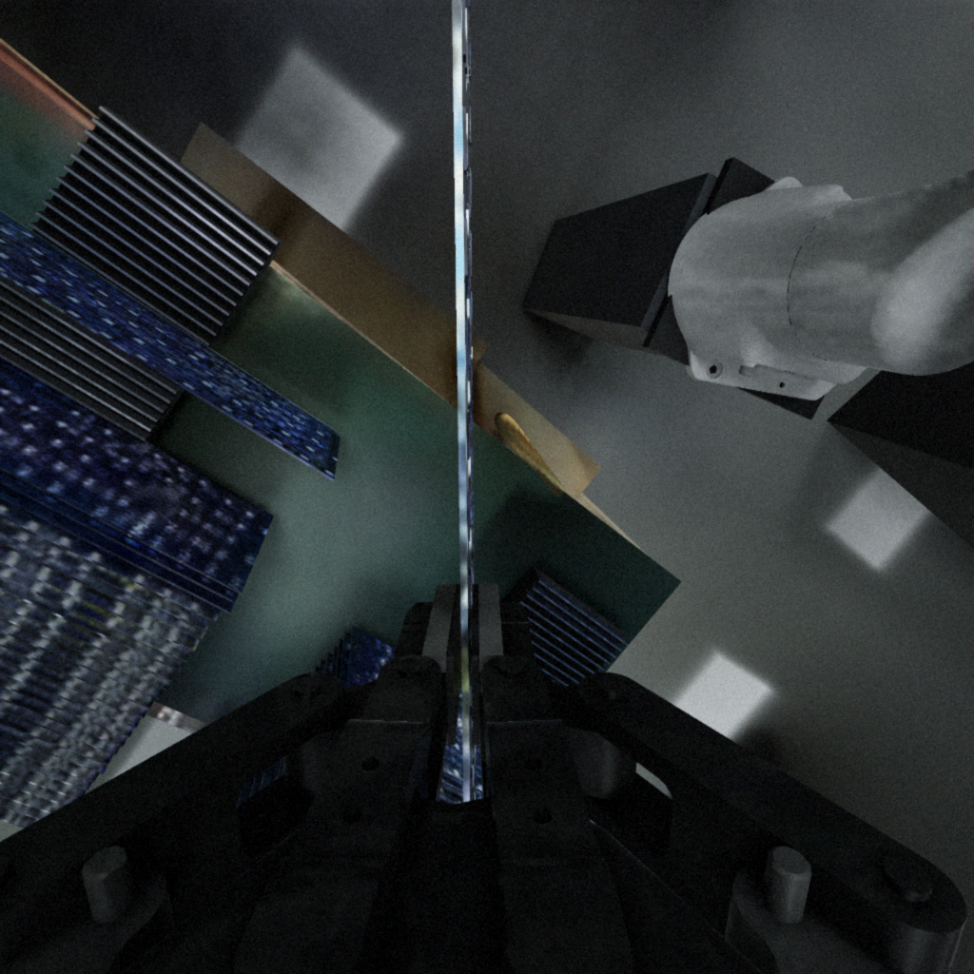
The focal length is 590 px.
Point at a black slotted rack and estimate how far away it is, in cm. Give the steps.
Location: (167, 213)
Edges: (117, 286), (193, 172)
Span in the image = √((193 − 117)² + (286 − 172)²) = 137 px
Actual span ≈ 9.9 cm
Distance = focal length × actual span ÷ span in the image = 590 × 9.9 ÷ 137 = 42.6 cm
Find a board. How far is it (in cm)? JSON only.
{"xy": [463, 10], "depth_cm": 11.1}
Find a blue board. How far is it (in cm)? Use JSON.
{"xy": [187, 502], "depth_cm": 44.3}
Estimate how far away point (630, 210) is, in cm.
65.5
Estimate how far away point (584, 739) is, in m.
0.107
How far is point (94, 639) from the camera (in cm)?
39.6
